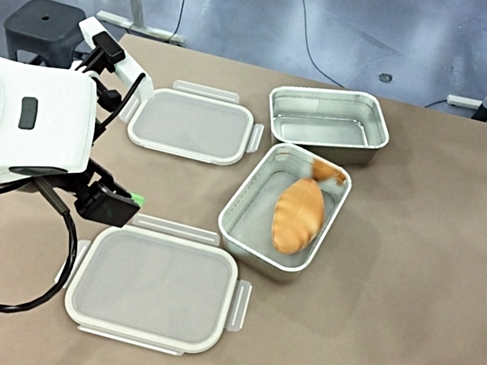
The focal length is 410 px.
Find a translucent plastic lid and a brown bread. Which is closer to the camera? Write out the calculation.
Translucent plastic lid: pixel (128, 298), depth ≈ 48.9 cm
Brown bread: pixel (303, 218), depth ≈ 54.5 cm
Comparison: 48.9 < 54.5
Closer to the camera: translucent plastic lid
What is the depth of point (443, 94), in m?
2.28
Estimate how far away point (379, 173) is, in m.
0.67
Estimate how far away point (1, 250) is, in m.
0.52
